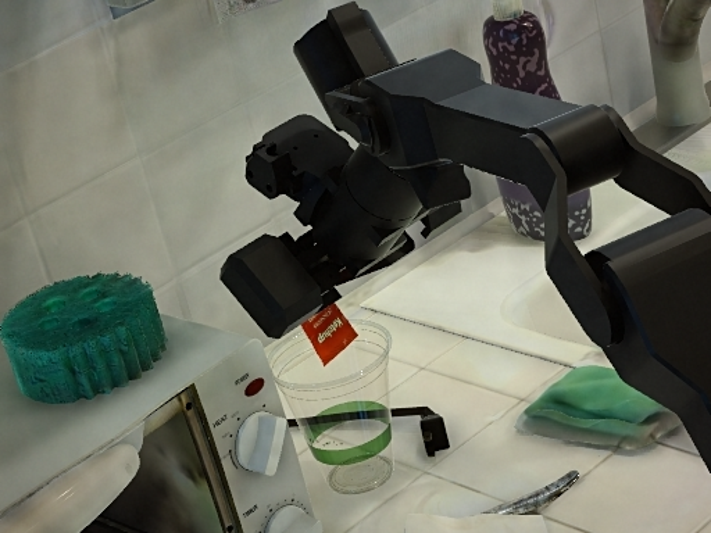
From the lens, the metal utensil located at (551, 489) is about one hundred twenty-six centimetres away.
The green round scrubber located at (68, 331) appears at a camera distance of one hundred eleven centimetres.
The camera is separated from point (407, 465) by one hundred thirty-three centimetres.
